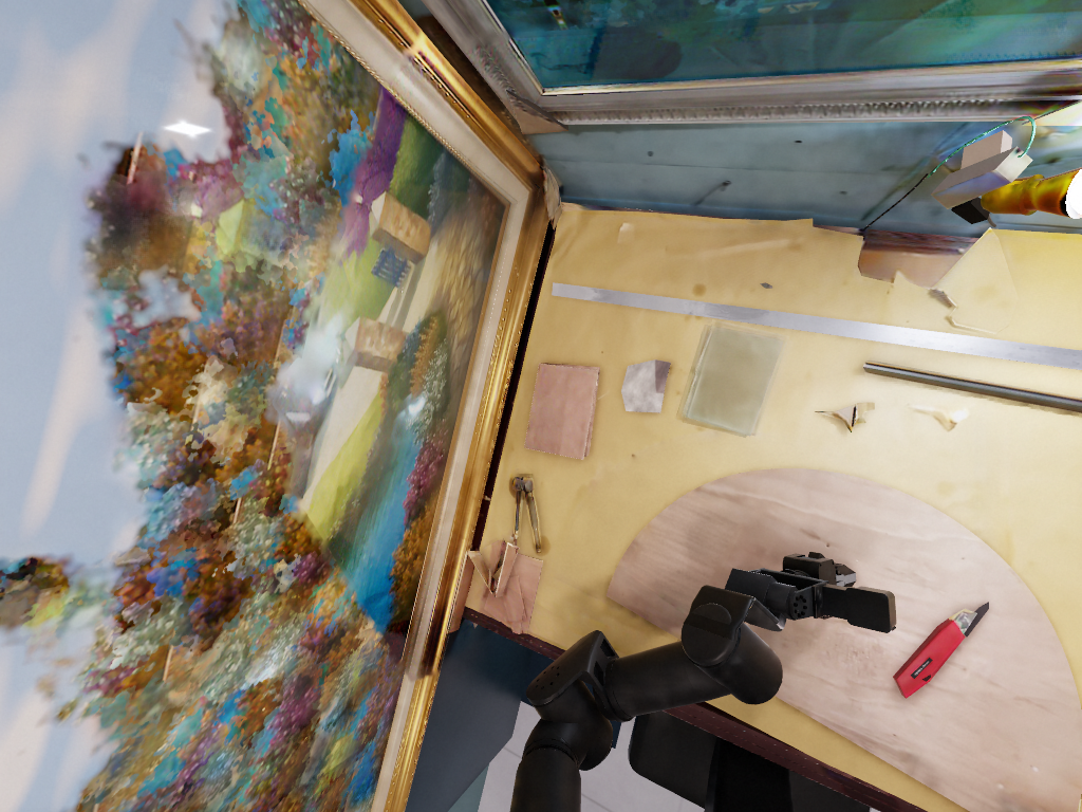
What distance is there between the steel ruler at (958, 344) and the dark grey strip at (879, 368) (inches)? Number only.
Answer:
4.6
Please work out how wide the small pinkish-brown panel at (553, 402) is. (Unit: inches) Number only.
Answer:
5.1
